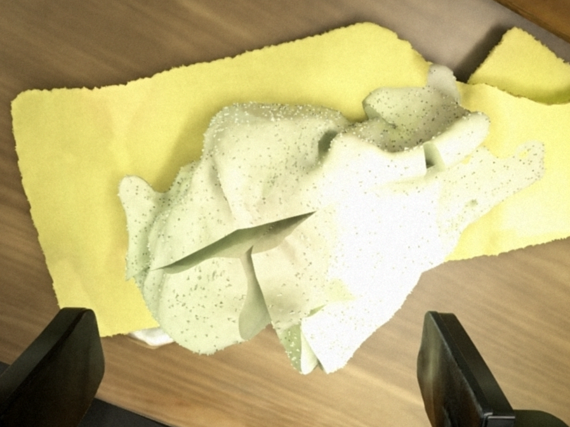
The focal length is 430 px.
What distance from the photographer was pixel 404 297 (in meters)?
0.226

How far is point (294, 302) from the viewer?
6.74 inches

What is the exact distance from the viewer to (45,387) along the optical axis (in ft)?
0.287

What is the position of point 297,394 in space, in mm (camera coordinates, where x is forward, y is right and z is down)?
(324, 9, 138)

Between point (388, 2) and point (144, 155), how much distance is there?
164 millimetres

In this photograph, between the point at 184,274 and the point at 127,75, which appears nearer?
the point at 184,274

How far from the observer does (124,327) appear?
11.44 inches

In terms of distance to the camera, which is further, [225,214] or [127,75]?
[127,75]

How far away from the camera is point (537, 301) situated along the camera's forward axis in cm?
30.0

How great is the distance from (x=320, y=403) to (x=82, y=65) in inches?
11.19

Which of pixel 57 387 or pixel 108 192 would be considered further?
pixel 108 192

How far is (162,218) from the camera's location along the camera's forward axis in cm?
20.5

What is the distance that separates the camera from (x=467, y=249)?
281mm

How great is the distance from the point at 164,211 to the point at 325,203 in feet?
0.271

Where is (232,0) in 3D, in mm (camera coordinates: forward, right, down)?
(235, -29, -117)

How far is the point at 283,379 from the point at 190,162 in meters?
0.176

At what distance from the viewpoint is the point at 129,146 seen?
0.252m
